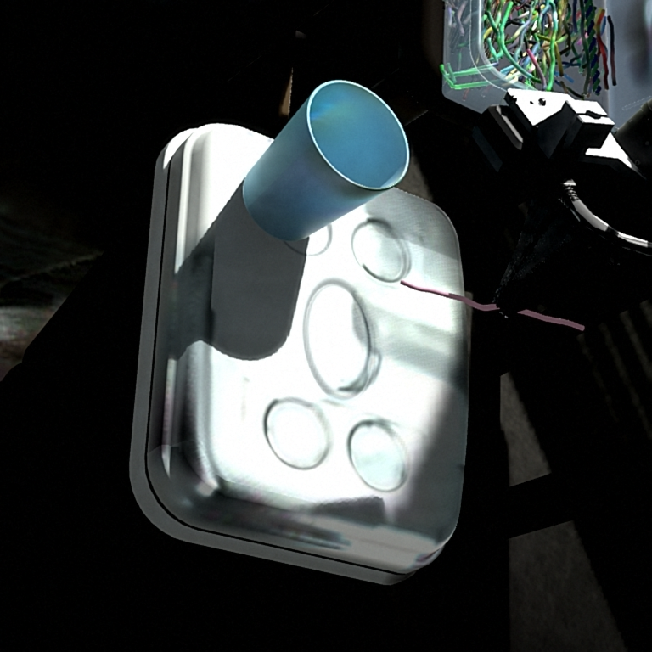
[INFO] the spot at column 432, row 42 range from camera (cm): 94
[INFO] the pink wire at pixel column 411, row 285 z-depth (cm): 72
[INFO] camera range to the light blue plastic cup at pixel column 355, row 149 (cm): 84
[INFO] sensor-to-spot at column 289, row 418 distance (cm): 80
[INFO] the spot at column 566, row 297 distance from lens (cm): 126
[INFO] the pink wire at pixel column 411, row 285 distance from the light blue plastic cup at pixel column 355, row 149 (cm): 15
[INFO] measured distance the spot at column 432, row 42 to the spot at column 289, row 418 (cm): 30
